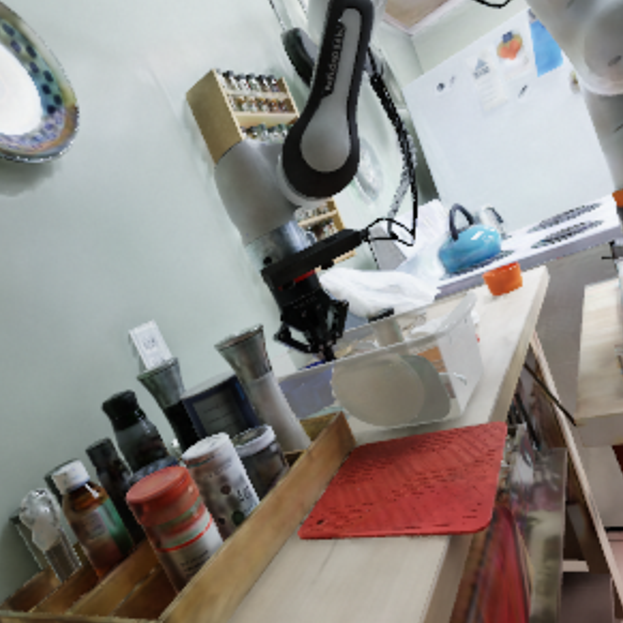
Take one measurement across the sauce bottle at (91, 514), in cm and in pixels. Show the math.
Actual size ≈ 11.3 cm
Edge pixels: (65, 467), (117, 562)
Size in the image = sqrt((117 - 65)^2 + (562 - 467)^2) = 108 px
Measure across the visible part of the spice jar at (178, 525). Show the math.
Actual size ≈ 9.6 cm
Edge pixels: (150, 473), (201, 567)
Size in the image = sqrt((201 - 150)^2 + (567 - 473)^2) = 107 px
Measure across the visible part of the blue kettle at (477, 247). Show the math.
Actual size ≈ 16.9 cm
Edge pixels: (445, 236), (498, 254)
Size in the image = sqrt((498 - 445)^2 + (254 - 236)^2) = 56 px
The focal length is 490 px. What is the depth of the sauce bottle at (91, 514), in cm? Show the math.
Depth = focal length * actual size / size in the image = 490 * 11.3 / 108 = 51.3 cm
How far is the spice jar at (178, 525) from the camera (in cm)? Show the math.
Depth = focal length * actual size / size in the image = 490 * 9.6 / 107 = 44.0 cm
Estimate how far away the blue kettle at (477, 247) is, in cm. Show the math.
Depth = focal length * actual size / size in the image = 490 * 16.9 / 56 = 147.9 cm
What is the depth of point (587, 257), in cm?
126.2
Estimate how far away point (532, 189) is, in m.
2.070
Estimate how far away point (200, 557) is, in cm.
41.2
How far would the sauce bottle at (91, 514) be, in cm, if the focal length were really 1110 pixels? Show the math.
Depth = focal length * actual size / size in the image = 1110 * 11.3 / 108 = 116.1 cm
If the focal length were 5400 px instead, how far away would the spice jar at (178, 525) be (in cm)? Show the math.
Depth = focal length * actual size / size in the image = 5400 * 9.6 / 107 = 484.5 cm
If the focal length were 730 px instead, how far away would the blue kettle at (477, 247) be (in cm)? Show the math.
Depth = focal length * actual size / size in the image = 730 * 16.9 / 56 = 220.3 cm
